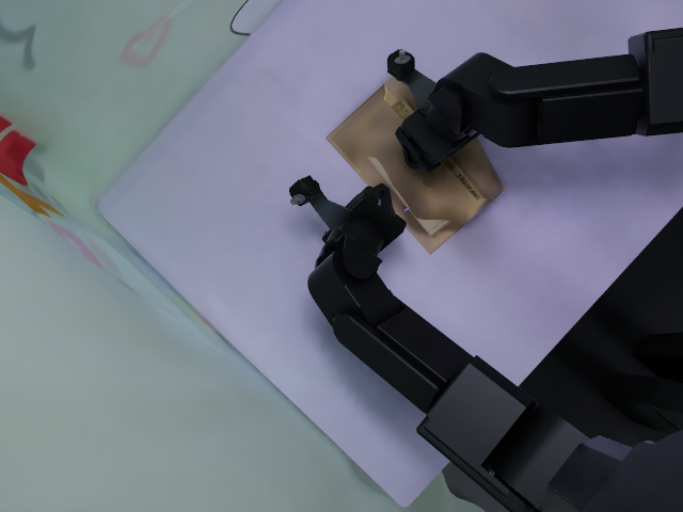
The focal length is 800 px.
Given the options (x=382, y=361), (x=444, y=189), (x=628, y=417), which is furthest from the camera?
(x=628, y=417)

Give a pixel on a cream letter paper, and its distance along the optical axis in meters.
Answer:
[448, 162], 1.058 meters

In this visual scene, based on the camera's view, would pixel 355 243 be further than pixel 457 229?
No

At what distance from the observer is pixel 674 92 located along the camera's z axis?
0.795 meters

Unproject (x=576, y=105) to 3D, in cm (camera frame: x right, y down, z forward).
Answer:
(24.2, -15.5, 81.7)

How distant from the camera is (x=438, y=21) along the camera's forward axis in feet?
3.589

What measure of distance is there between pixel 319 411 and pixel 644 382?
54.5 centimetres

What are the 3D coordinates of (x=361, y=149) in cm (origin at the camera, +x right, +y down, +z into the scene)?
(2.7, -14.4, 108.0)

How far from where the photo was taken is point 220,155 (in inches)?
43.61

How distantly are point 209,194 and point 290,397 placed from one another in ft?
0.981

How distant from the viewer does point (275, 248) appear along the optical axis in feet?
3.554

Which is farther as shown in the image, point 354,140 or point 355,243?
point 354,140

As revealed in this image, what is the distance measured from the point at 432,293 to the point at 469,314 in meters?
0.054

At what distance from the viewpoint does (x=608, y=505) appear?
0.501m

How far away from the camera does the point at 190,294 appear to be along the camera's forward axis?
108.9 cm

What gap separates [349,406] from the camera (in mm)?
1047

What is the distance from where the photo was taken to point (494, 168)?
3.482ft

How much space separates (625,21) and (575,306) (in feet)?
1.276
